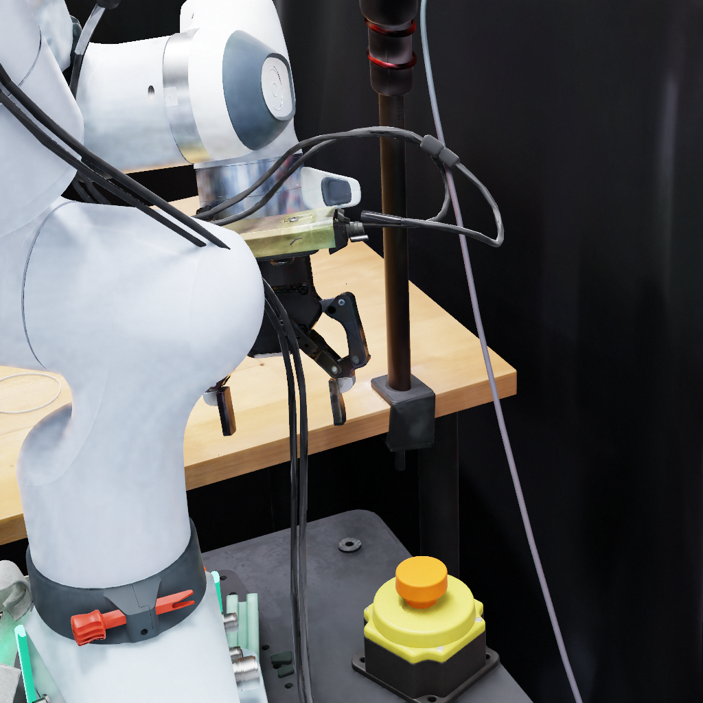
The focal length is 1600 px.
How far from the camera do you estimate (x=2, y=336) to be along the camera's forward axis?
97.9 centimetres

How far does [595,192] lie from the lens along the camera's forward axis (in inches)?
65.84

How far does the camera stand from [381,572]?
136.3cm

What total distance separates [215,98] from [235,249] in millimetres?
201

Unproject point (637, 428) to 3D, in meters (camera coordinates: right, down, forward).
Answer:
(0.316, 0.085, 1.764)

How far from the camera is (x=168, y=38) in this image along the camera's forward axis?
115.4cm

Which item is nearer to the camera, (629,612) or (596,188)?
(596,188)

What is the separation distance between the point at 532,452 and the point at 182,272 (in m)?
1.039

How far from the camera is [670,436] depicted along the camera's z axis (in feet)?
5.650

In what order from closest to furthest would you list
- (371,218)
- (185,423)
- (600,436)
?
1. (185,423)
2. (371,218)
3. (600,436)

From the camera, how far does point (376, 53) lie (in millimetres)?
1416

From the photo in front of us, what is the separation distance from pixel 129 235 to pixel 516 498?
43.15 inches

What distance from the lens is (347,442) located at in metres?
1.566

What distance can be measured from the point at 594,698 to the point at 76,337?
1.233 m

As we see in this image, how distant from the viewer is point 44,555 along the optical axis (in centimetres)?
105.9

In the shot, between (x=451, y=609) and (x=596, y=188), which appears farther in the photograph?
(x=596, y=188)

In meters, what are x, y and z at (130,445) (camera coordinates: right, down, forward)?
(-0.139, 0.059, 1.002)

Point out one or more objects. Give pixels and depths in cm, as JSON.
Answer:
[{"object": "yellow emergency stop button", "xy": [447, 647], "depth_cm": 119.5}]
